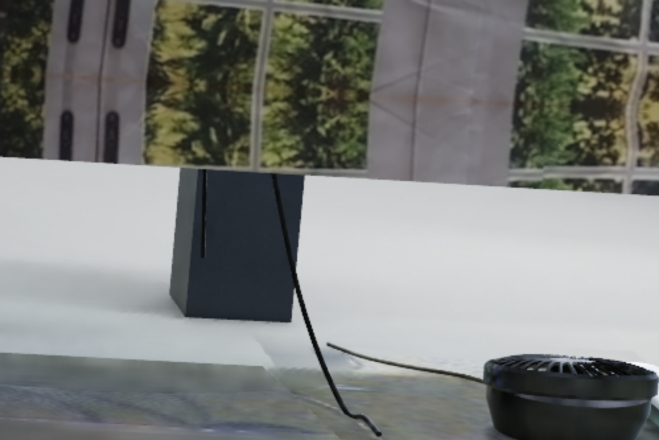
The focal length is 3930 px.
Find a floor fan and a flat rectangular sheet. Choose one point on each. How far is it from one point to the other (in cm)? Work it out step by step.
Floor fan: at (517, 383), depth ~ 457.0 cm
Flat rectangular sheet: at (71, 416), depth ~ 448.9 cm
Difference across the image ~ 51.2 cm
Depth difference = 457.0 - 448.9 = 8.1 cm
Straight-line distance = sqrt(difference across the image**2 + depth difference**2) = sqrt(51.2**2 + 8.1**2) = 51.8 cm
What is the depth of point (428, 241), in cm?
577.7
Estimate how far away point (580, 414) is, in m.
4.56
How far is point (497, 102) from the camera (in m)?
4.08
